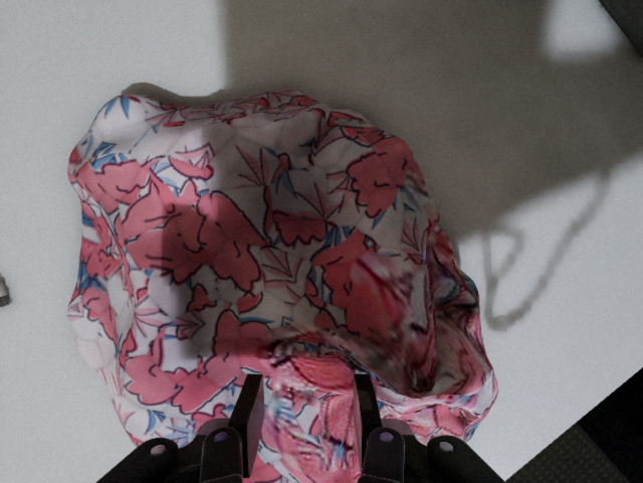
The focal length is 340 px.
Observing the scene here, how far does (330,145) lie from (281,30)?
107 millimetres

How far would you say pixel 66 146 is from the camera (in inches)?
8.68

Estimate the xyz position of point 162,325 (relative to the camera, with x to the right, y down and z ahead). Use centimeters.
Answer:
(-8.1, 4.3, 17.3)

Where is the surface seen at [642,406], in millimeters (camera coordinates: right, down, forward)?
(866, 443, 911)

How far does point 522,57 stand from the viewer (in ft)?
0.722

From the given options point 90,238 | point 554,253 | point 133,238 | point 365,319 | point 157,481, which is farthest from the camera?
point 554,253

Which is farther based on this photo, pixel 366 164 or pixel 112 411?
pixel 112 411

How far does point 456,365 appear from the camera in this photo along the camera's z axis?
0.158m

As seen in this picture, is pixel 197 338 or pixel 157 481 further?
pixel 197 338

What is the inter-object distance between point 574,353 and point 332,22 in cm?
28.8

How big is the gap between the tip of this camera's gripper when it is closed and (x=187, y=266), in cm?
8.7

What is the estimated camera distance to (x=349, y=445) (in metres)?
0.190

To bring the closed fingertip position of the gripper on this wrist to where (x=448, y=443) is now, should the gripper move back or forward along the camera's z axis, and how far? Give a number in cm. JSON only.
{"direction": "back", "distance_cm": 5.2}

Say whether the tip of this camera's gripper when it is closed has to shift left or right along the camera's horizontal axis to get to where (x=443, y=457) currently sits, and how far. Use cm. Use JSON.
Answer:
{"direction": "right", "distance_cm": 4.3}

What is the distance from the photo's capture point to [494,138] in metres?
0.227

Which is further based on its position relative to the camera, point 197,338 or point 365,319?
point 197,338

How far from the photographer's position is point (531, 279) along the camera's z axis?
0.242m

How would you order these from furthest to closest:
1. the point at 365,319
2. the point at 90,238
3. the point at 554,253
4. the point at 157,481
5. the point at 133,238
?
the point at 554,253
the point at 90,238
the point at 133,238
the point at 365,319
the point at 157,481

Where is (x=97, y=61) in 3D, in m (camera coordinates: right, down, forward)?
(-0.141, -0.113, 0.214)

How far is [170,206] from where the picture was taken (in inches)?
6.83

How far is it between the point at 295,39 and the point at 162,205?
134 mm

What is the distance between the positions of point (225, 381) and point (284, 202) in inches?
4.15

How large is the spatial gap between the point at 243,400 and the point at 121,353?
86mm

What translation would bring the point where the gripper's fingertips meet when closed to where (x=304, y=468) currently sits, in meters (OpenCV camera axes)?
(-0.003, 0.052, 0.024)

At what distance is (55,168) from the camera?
22.2 centimetres

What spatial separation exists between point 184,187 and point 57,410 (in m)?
0.208

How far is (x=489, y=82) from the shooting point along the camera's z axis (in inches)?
8.72
